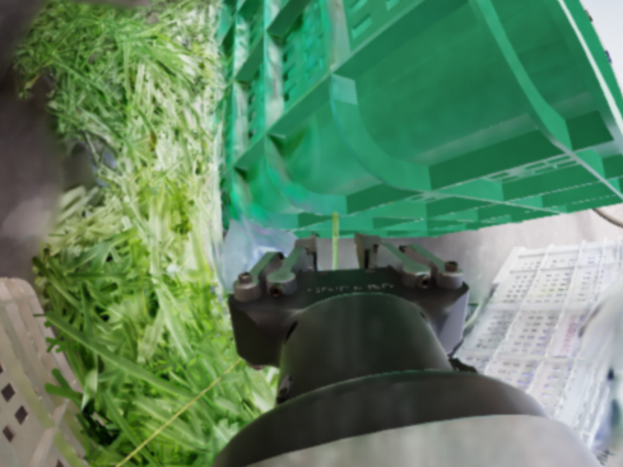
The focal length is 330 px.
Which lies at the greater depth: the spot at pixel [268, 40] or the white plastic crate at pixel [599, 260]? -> the white plastic crate at pixel [599, 260]
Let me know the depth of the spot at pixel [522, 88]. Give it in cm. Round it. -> approximately 9 cm
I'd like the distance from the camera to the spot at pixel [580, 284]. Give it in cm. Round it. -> approximately 46 cm
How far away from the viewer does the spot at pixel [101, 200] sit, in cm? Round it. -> approximately 30 cm
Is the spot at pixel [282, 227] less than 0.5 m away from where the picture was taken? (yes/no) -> yes
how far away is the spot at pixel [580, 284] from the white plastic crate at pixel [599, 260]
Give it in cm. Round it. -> approximately 8 cm
